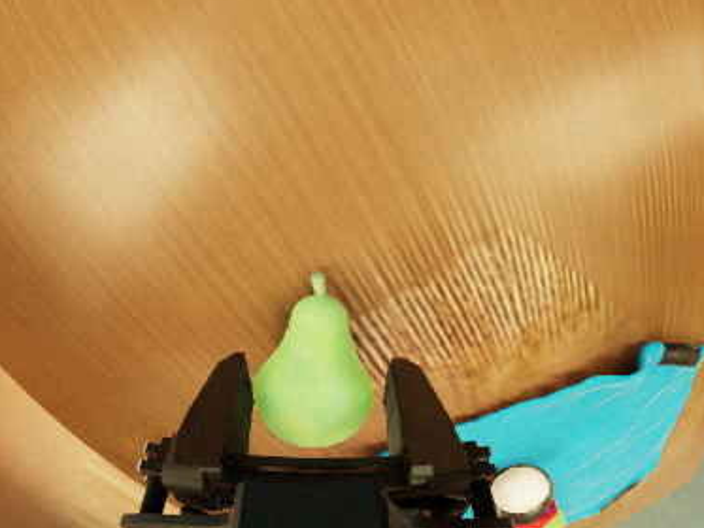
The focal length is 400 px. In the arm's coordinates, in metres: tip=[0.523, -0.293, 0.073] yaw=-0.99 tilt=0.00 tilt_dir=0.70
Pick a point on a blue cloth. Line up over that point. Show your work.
Blue cloth: at (629, 417)
Where the gripper would land: (320, 346)
Gap right in the image ≈ 0.201 m
Gap up in the image ≈ -0.089 m
Image right, in the arm's axes = (cos(yaw), sin(yaw)) = (cos(-0.99), sin(-0.99)) = (0.549, -0.836)
Image up, in the arm's axes = (-sin(yaw), cos(yaw)) = (0.836, 0.549)
Move = gap right × image right + gap up × image up = 0.201 × (0.549, -0.836) + (-0.089) × (0.836, 0.549) = (0.036, -0.217) m
Goal = tip + move = (0.523, -0.293) + (0.036, -0.217) = (0.559, -0.510) m
Distance to move = √(0.036² + (-0.217)²) = 0.220 m
Already lined up (within 0.02 m)? 0.220 ≥ 0.02, so no
